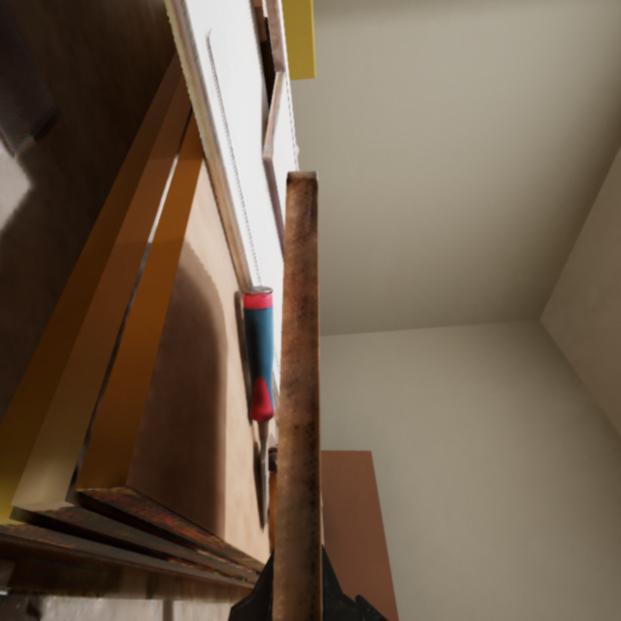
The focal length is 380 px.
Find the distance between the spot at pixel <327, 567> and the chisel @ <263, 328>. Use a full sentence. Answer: The real-world distance between the spot at pixel <327, 567> and the chisel @ <263, 328> is approximately 24.9 cm.
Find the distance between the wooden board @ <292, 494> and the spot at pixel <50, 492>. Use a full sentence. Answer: The real-world distance between the wooden board @ <292, 494> and the spot at pixel <50, 492> is approximately 9.6 cm.
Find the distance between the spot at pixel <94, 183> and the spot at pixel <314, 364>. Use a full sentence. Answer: The real-world distance between the spot at pixel <94, 183> and the spot at pixel <314, 364> is approximately 36.0 cm.
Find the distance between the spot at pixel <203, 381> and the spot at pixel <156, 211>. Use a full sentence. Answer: The real-world distance between the spot at pixel <203, 381> and the spot at pixel <156, 211> is approximately 11.5 cm.
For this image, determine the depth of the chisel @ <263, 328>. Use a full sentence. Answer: Along the camera's viewing axis, the chisel @ <263, 328> is 36.1 cm out.
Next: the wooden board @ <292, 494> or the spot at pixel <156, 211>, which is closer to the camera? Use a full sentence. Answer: In this photo, of the wooden board @ <292, 494> and the spot at pixel <156, 211>, the one closer to the camera is the wooden board @ <292, 494>.
